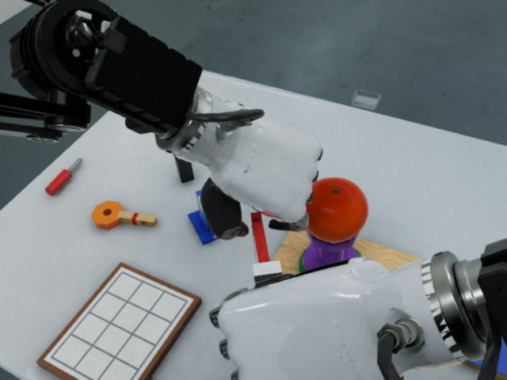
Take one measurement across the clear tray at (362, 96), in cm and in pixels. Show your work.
Real size ≈ 10.1 cm
Edge pixels: (352, 97), (378, 102)
Apparent size = √((378 - 352)² + (102 - 97)²) = 26 px
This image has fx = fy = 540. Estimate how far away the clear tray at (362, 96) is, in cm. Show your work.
Depth = focal length · real size / apparent size = 540 · 10.1 / 26 = 209.8 cm
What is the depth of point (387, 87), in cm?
206.2
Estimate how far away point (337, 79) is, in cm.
212.0
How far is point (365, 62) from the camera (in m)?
2.188
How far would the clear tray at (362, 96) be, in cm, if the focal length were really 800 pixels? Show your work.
Depth = focal length · real size / apparent size = 800 · 10.1 / 26 = 310.8 cm
